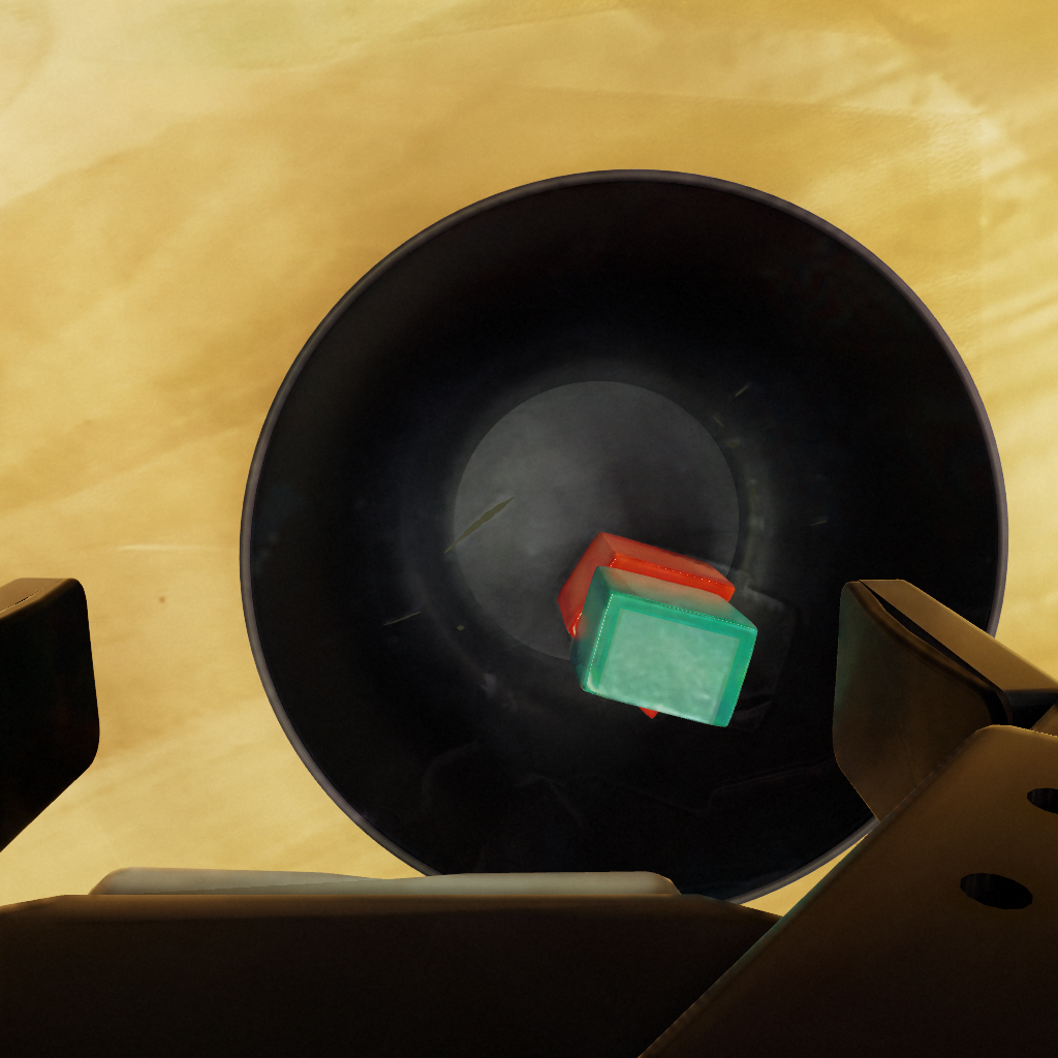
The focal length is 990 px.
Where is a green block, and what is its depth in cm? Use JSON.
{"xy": [657, 655], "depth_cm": 21.1}
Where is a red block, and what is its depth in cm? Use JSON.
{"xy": [685, 566], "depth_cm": 25.5}
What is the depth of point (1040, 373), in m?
0.28
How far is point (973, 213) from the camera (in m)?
0.28
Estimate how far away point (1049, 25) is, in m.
0.27
